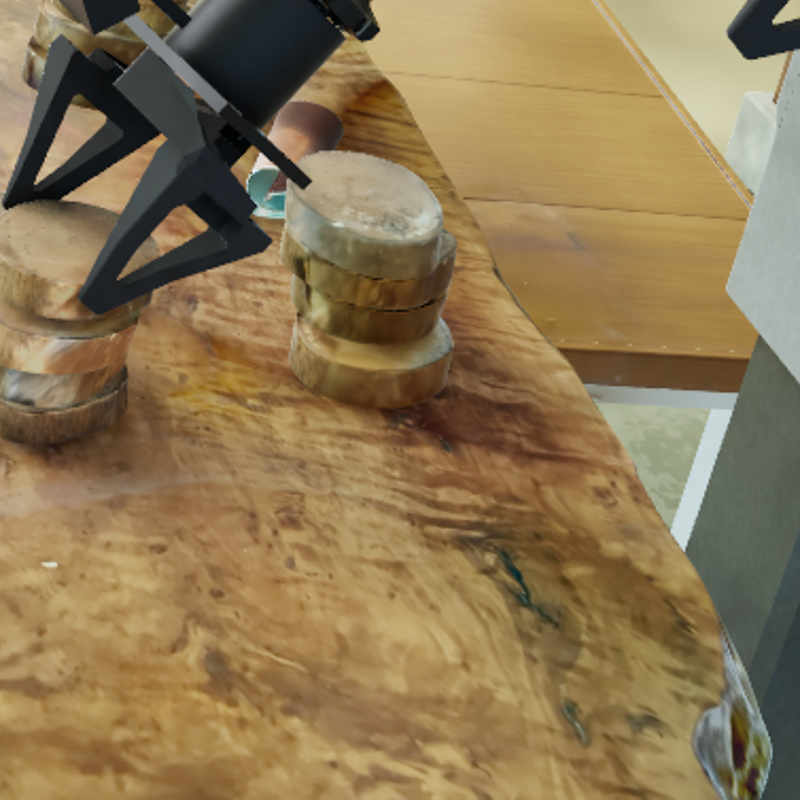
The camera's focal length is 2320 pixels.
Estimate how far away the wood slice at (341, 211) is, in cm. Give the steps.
True size ≈ 7.3 cm
Edge pixels: (284, 203), (443, 226)
Size in the image = √((443 − 284)² + (226 − 203)²) = 161 px
Depth = focal length × true size / size in the image = 2320 × 7.3 / 161 = 105.2 cm
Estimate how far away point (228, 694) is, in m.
0.870
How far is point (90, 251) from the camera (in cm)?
98.5
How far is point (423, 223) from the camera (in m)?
1.057
